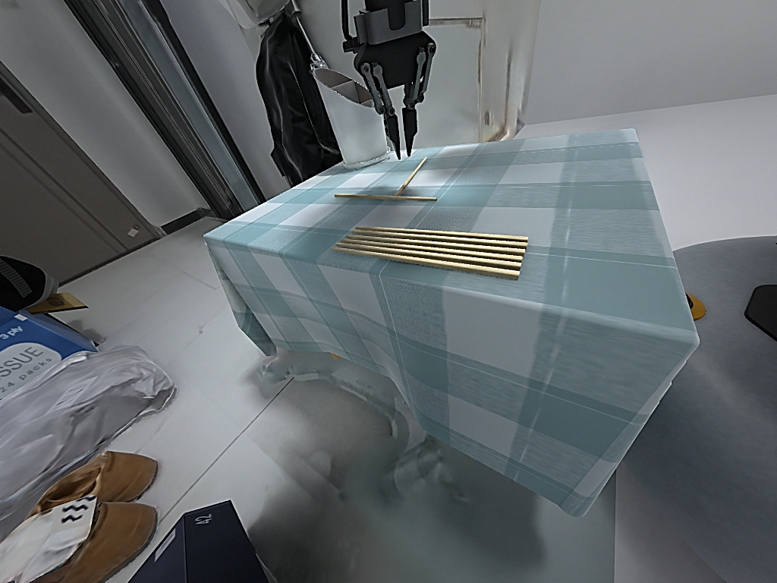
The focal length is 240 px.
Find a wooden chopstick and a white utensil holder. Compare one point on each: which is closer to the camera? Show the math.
Wooden chopstick: at (405, 247), depth ~ 25.2 cm
White utensil holder: at (357, 125), depth ~ 49.9 cm
Compare the depths: 25.2 < 49.9
Closer: wooden chopstick
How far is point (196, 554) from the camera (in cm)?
31.5
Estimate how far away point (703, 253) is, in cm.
39.4
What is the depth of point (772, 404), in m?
0.237
